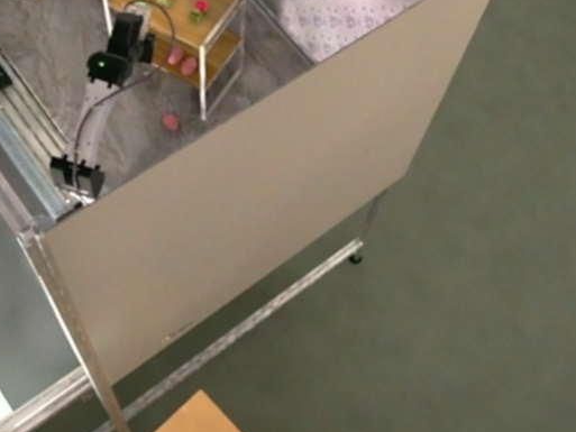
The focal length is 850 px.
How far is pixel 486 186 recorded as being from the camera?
10.698 ft

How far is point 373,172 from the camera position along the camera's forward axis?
2.19m

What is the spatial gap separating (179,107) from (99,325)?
853 mm

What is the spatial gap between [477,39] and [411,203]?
0.85m

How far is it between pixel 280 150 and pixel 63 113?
3.226 ft

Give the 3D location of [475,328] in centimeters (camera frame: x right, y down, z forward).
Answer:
(66.7, 39.6, 303.3)

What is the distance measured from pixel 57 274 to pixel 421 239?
2045mm

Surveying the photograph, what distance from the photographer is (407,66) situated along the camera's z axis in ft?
5.53

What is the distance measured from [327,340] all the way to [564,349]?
849 millimetres

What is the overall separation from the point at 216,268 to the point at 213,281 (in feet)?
0.26

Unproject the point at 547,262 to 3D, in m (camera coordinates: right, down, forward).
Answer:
(0.969, 0.171, 3.158)

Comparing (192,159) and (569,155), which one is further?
(569,155)

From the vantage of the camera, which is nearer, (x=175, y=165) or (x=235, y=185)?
(x=175, y=165)

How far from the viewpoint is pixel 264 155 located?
5.107 feet

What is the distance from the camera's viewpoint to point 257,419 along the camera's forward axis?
2848 millimetres

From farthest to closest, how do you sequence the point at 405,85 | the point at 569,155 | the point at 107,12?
the point at 569,155
the point at 107,12
the point at 405,85

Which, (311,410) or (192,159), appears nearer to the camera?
(192,159)

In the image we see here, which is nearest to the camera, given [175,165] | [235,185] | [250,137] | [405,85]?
[175,165]

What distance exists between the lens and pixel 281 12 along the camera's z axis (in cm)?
250.6

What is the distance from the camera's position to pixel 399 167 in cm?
234.1

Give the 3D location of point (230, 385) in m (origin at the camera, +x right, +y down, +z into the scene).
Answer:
(-0.188, 0.558, 2.883)

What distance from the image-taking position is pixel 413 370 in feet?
9.69

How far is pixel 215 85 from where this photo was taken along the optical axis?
2429 mm
